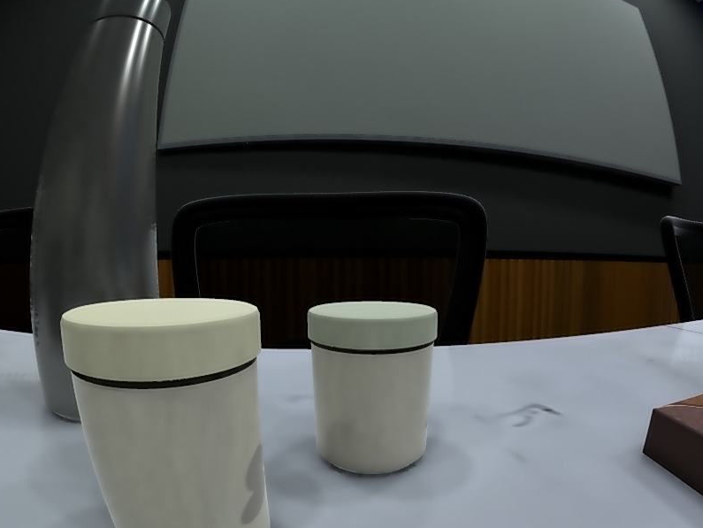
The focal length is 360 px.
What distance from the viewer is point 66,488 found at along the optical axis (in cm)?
8.5

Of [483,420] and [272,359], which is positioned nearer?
[483,420]

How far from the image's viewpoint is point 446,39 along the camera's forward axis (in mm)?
1193

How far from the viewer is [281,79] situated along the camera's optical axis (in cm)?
116.4

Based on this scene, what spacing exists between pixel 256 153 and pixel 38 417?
117.1cm

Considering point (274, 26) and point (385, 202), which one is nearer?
point (385, 202)

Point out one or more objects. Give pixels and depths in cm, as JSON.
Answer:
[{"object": "cream container", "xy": [378, 394], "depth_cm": 12.0}, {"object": "gray thermos bottle", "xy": [101, 216], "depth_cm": 14.9}]

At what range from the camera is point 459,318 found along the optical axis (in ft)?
1.516

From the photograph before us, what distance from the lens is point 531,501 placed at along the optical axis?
0.311ft

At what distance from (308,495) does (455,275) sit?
0.415 meters

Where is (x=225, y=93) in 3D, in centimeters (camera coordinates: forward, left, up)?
(115.4, 45.8, 62.1)

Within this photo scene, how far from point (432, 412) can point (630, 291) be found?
165.6cm

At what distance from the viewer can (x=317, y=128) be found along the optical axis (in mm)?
1171

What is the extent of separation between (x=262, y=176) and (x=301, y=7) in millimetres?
718

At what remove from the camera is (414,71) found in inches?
46.74

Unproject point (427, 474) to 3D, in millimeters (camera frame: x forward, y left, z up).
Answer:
(121, -30, -82)

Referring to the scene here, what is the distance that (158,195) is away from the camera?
1.167 metres

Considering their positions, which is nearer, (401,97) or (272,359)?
(272,359)
